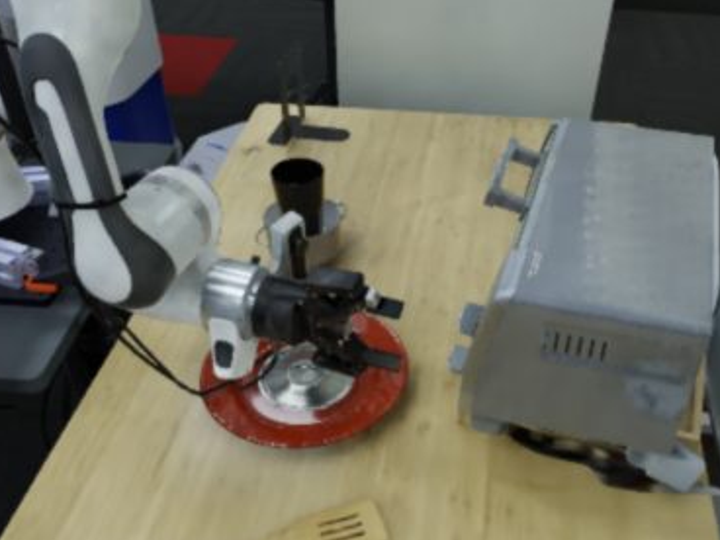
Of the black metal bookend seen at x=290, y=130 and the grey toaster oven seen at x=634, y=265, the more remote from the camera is the black metal bookend.
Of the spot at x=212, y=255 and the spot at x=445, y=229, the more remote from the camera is the spot at x=445, y=229.
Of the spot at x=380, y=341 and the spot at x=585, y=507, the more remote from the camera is the spot at x=380, y=341.
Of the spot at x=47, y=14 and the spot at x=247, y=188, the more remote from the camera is the spot at x=247, y=188.
